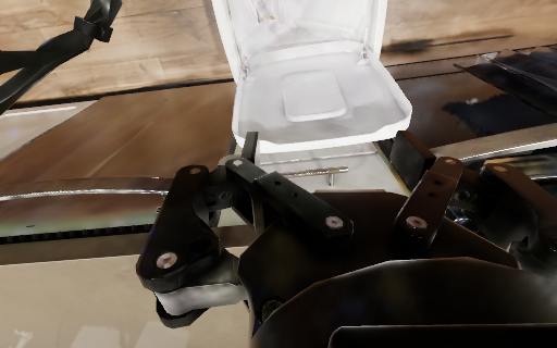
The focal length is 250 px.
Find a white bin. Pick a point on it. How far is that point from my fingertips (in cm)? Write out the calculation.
Where the fingertips would meet: pixel (322, 135), depth ~ 17.0 cm
White bin: pixel (297, 83), depth ~ 47.8 cm
Forward = object depth - fingertip depth = 47.8 - 17.0 = 30.8 cm
Right of the fingertips ~ 0.6 cm
Down from the fingertips ~ -14.9 cm
Straight-line distance = sqrt(forward**2 + right**2 + down**2) = sqrt(30.8**2 + 0.6**2 + (-14.9)**2) = 34.2 cm
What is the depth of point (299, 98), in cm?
43.9
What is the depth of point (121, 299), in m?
0.395
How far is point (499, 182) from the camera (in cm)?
10.3
